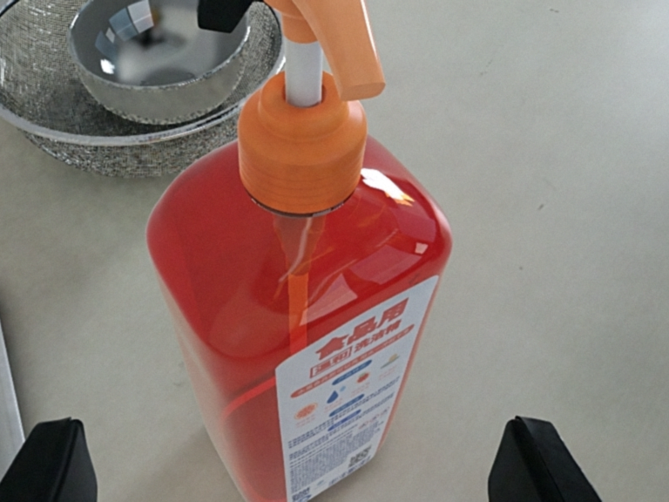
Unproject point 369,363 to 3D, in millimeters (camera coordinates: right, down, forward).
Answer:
(13, 41, 234)

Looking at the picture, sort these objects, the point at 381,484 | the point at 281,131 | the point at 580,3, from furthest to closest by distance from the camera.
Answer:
the point at 580,3, the point at 381,484, the point at 281,131

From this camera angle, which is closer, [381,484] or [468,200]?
[381,484]

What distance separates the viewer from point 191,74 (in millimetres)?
518

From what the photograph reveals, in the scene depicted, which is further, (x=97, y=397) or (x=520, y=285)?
(x=520, y=285)

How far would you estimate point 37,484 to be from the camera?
0.088 m

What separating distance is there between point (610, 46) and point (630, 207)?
0.620ft

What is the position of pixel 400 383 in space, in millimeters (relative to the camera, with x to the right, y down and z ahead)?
(27, 56, 275)

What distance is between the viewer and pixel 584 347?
0.408 m

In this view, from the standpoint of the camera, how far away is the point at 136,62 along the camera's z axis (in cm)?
51.6

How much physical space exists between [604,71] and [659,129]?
74mm

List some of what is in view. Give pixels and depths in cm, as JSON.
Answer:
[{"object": "orange soap bottle", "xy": [246, 261], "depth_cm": 18.3}, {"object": "silver mesh strainer bowl", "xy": [37, 136], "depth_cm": 39.7}]

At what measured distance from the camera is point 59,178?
46.6 centimetres

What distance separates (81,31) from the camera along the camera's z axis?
47.7 cm

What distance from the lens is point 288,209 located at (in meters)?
0.179

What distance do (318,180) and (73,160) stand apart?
0.294m

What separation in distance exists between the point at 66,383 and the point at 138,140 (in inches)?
5.91

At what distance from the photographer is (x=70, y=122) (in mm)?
485
